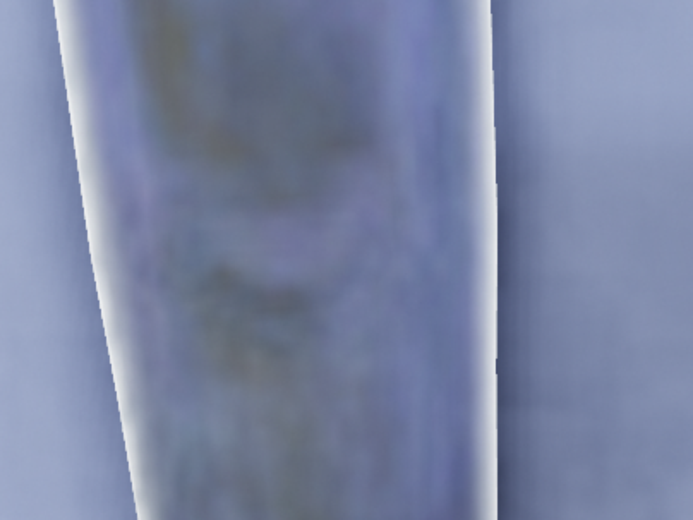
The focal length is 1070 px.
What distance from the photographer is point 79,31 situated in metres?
0.075

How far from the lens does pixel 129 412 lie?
0.084 metres

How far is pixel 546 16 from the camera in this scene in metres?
0.099

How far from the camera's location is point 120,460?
0.364ft

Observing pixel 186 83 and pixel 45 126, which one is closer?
pixel 186 83

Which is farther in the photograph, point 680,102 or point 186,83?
point 680,102

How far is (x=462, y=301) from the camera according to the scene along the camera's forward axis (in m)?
0.079

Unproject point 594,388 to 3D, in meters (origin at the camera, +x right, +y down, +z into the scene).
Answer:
(0.025, 0.013, 0.108)

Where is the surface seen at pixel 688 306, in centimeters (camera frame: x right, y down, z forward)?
(3.4, 0.5, 10.5)

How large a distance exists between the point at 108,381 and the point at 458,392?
1.70 inches

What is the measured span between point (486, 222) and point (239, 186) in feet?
0.063

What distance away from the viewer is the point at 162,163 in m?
0.075

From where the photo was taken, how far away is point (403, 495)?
0.261ft

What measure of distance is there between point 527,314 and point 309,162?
0.131 ft

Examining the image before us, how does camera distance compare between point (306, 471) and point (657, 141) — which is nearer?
point (306, 471)

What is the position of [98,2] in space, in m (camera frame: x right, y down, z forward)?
(-0.016, -0.017, 0.073)

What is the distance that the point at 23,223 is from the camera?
105 millimetres

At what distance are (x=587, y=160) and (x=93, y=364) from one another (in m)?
0.053

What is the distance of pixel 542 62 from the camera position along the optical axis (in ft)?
0.329
